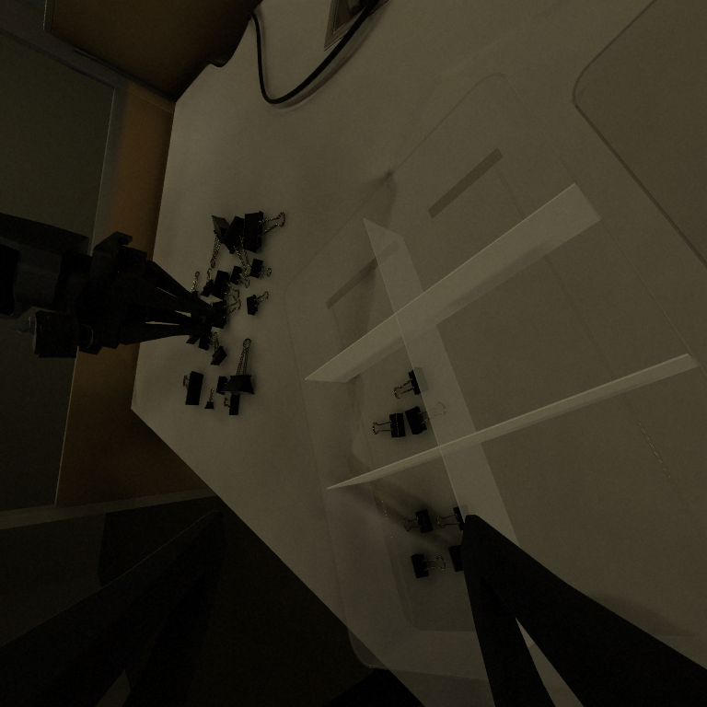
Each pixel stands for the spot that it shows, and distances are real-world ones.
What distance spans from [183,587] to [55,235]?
1.181 ft

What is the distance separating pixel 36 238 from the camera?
30.0cm

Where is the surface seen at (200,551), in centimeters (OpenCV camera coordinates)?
(-3.5, 4.5, 8.4)

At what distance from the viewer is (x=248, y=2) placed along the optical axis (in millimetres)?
637

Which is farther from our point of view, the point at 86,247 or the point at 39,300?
the point at 86,247

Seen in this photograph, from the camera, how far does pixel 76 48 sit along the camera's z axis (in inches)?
32.22

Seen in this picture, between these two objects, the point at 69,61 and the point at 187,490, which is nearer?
the point at 69,61

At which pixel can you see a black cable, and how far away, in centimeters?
[275,101], 51.4 centimeters

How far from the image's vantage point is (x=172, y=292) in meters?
0.373

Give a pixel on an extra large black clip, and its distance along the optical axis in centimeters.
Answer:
(244, 384), 51.3 centimeters

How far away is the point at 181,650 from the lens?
0.079 meters

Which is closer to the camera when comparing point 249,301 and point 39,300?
point 39,300

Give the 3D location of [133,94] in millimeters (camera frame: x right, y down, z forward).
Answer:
(-530, -623, 898)

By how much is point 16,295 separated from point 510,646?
39.2 cm

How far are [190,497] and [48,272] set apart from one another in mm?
971

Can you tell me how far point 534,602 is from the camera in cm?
6.6

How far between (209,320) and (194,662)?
32.3cm

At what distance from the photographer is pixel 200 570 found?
0.278ft

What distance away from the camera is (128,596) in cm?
6.1
